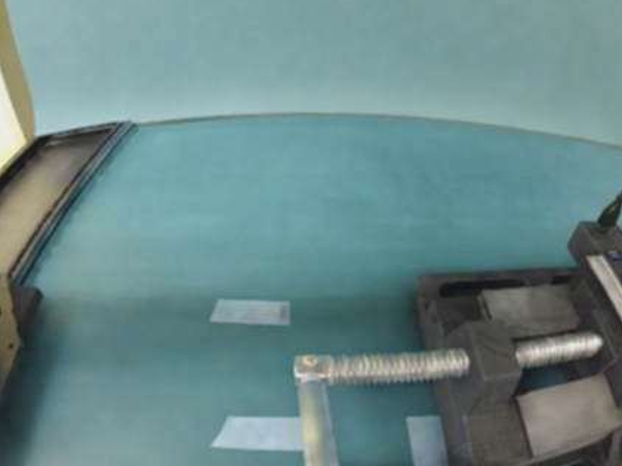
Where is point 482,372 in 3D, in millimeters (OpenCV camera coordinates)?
(71, 57, 129)

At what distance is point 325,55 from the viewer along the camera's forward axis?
39.6 centimetres

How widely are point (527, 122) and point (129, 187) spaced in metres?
0.510

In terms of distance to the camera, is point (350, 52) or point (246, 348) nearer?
point (246, 348)

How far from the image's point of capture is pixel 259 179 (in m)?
0.326

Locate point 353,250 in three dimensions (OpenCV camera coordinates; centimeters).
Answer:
(3.0, 1.3, 25.7)

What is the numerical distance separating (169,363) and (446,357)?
150 millimetres

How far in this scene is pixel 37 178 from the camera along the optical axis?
0.365m

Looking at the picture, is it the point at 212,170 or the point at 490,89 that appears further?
the point at 490,89

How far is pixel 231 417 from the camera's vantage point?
0.540 ft

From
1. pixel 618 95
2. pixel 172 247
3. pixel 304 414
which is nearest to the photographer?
pixel 304 414

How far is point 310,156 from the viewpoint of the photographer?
0.358m

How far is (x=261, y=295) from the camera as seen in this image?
0.226 m

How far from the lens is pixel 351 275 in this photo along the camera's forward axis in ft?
0.783

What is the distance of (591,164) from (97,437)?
23.28 inches

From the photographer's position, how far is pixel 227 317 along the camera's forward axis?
0.213m

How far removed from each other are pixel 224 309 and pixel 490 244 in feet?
0.680
